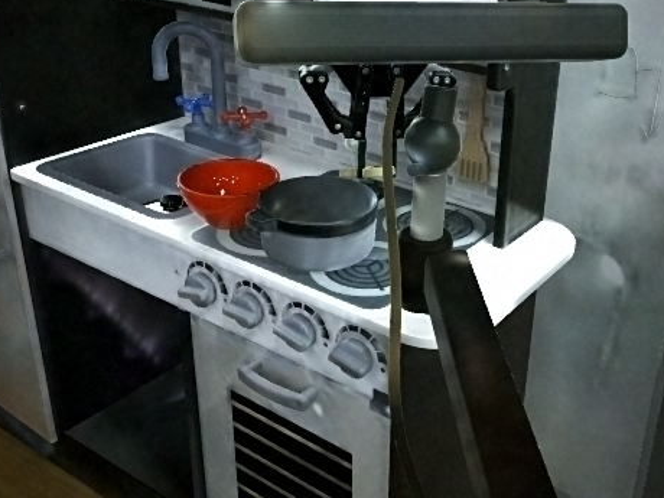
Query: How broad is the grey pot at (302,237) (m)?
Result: 0.127 m
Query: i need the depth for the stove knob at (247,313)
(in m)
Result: 0.844 m
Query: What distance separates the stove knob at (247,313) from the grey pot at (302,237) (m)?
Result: 0.115 m
